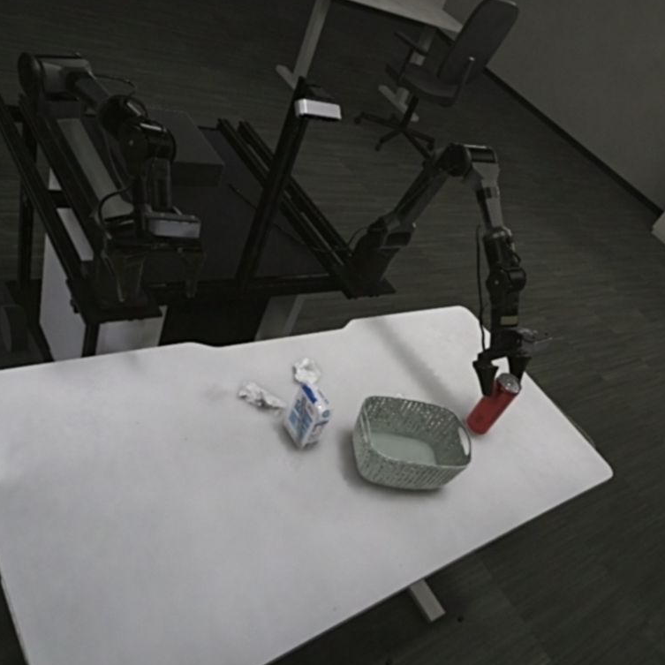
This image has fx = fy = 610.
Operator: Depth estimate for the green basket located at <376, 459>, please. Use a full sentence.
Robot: The green basket located at <376, 459> sits 1.05 m from the camera.
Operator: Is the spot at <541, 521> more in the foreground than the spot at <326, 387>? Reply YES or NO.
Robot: NO
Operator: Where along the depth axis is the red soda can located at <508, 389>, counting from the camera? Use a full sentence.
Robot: The z-distance from the camera to the red soda can located at <508, 389> is 1.22 m.
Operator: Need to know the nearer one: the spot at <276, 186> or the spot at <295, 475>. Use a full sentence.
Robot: Looking at the spot at <276, 186> and the spot at <295, 475>, what sits nearer the lens is the spot at <295, 475>.
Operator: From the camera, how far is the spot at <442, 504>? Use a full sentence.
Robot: The range from the camera to the spot at <442, 504> is 1.13 m.
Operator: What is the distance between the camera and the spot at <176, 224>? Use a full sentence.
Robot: In this image, the depth of the spot at <176, 224> is roughly 0.92 m.
